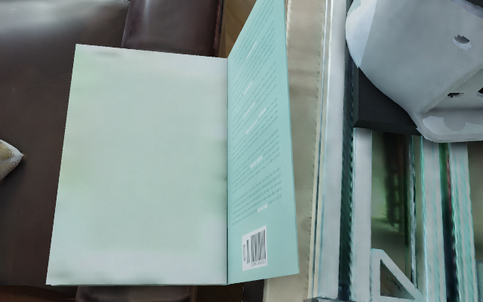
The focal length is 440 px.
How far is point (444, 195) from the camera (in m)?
0.347
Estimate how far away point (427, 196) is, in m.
0.333
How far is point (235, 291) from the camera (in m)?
1.049
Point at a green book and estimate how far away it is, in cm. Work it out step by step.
Location: (158, 143)
Edge pixels: (160, 52), (173, 285)
Apparent size = sqrt((173 - 160)^2 + (285 - 52)^2) = 233 px
Physical size: about 23.5 cm
Depth = focal length * physical size / apparent size = 440 * 23.5 / 233 = 44.4 cm
